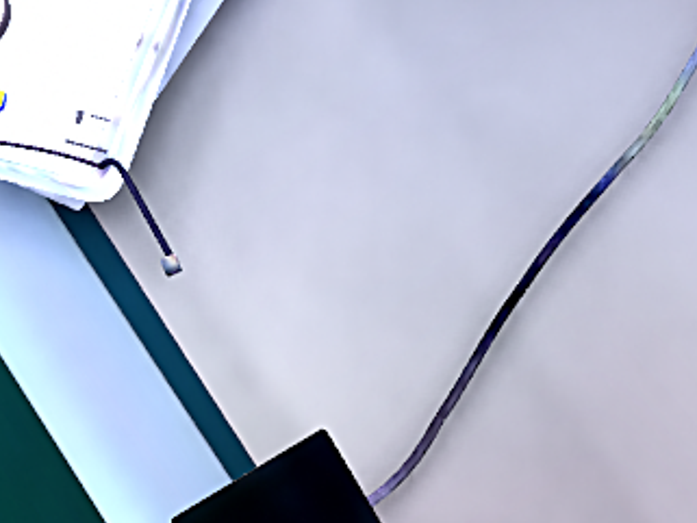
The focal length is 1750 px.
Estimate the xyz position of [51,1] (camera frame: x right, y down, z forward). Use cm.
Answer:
(-8.9, -7.8, 52.9)

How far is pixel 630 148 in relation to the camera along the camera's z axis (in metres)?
0.505

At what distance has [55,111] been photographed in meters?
0.516

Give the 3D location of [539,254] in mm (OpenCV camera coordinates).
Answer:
(55, -2, 499)

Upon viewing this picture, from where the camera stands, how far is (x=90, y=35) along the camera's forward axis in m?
0.523

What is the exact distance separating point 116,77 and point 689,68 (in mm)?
168

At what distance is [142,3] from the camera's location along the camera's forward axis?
1.720ft

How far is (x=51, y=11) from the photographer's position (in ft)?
1.732

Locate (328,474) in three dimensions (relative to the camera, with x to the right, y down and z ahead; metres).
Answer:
(-0.004, 0.046, 0.383)

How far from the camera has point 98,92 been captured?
51.6cm

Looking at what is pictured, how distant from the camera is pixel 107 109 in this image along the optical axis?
0.513m

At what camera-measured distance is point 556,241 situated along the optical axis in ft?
1.640

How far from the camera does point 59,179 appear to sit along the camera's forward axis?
1.658 feet
